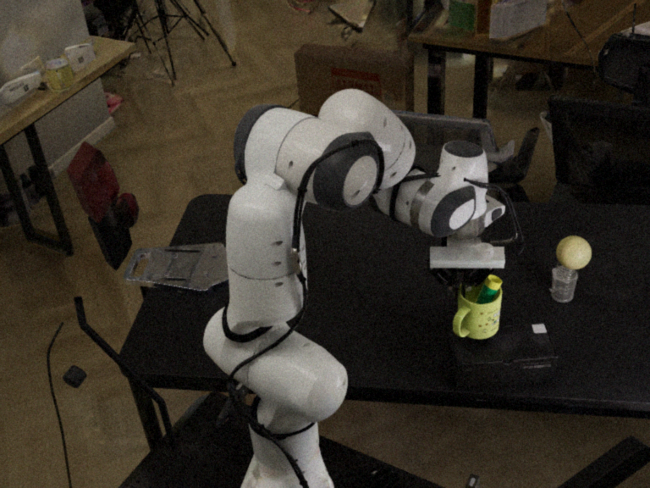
line length the silver metal plate located at [192, 269] to the spring-mounted yellow ball located at [570, 257]: 0.9 meters
farther of the silver metal plate located at [192, 269] and the point at [96, 434]: the point at [96, 434]
the black box located at [510, 341] observed depth: 1.7 meters
closer one (the point at [341, 414], the spring-mounted yellow ball located at [570, 257]): the spring-mounted yellow ball located at [570, 257]
the black box located at [510, 341] to the point at [96, 434] dist: 1.5 meters
depth of the point at [510, 462]: 2.5 meters
the point at [43, 459] or the point at [451, 352] nearer camera: the point at [451, 352]
the point at [30, 85] distance from viewpoint: 3.0 meters
